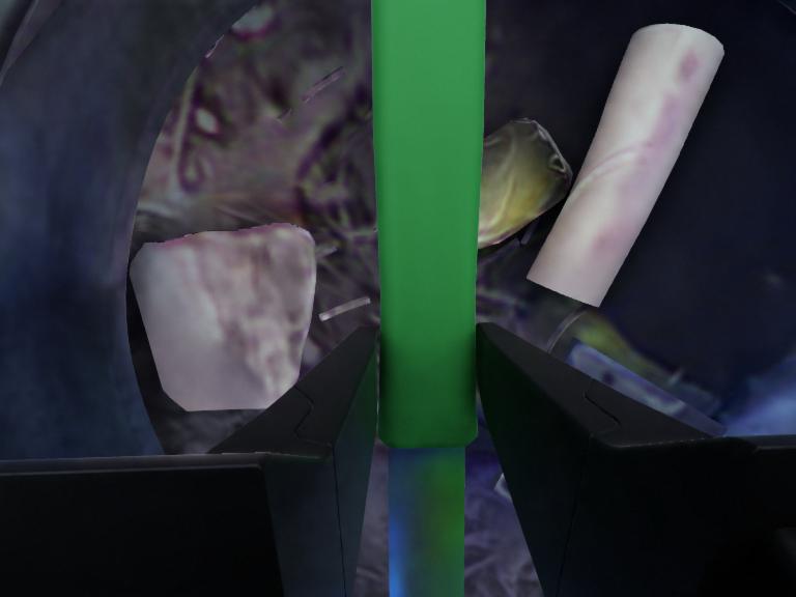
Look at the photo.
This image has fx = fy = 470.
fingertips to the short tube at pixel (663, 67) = 190 millimeters
